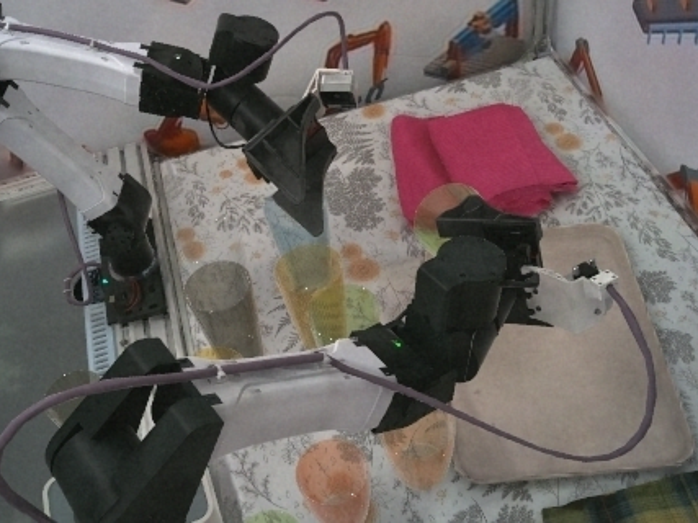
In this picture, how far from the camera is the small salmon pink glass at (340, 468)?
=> roughly 0.949 meters
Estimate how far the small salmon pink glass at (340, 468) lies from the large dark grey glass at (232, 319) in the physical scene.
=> roughly 0.219 meters
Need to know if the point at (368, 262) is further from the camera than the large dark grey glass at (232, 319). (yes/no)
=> yes
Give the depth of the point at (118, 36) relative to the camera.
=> roughly 1.339 meters
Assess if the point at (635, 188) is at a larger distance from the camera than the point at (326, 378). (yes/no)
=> yes
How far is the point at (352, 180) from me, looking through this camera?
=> roughly 1.342 meters
